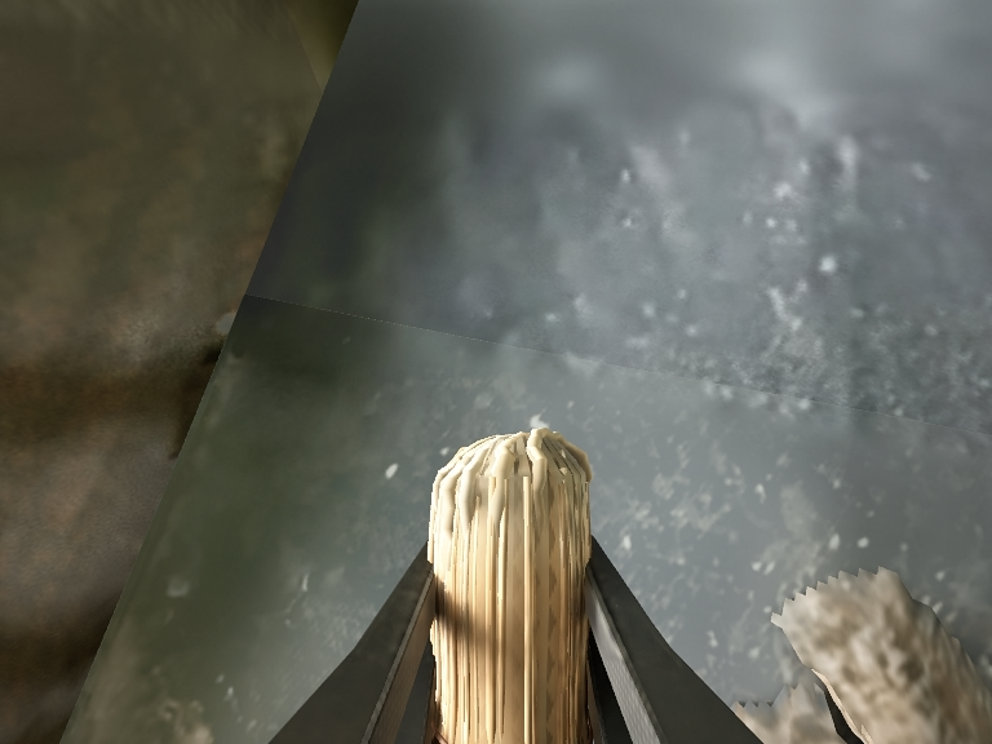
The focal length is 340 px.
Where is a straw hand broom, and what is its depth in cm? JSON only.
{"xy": [497, 676], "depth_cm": 6.5}
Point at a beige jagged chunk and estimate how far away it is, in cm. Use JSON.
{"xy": [915, 674], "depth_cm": 13.9}
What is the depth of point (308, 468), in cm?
17.8
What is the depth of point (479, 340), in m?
0.191
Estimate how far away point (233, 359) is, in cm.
19.0
